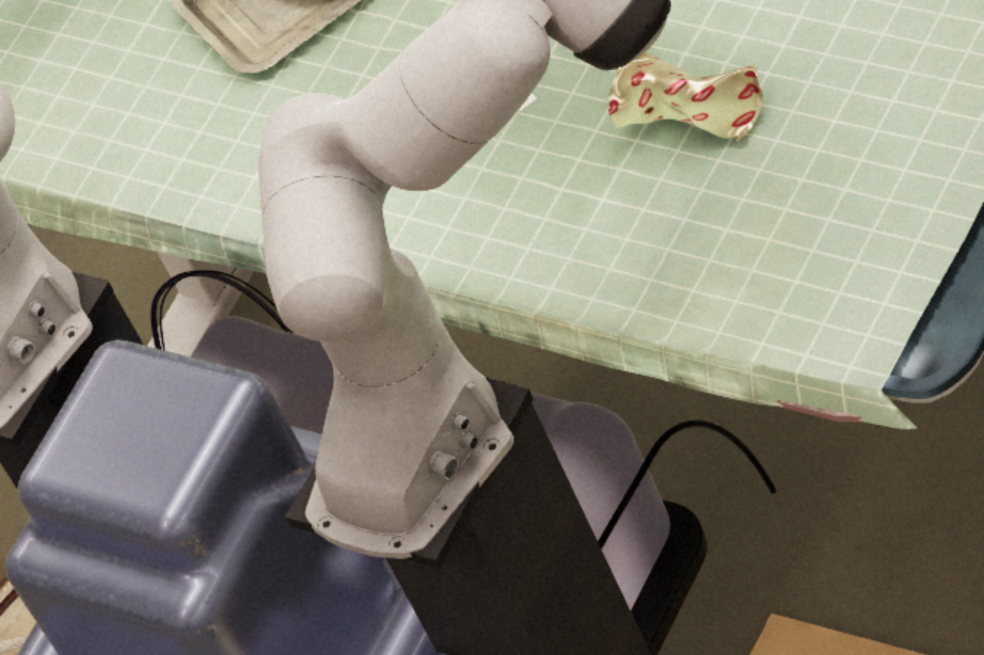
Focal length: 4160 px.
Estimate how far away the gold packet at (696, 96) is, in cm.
410.6
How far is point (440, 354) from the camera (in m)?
3.899
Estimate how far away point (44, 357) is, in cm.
422.2
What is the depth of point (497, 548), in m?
4.036
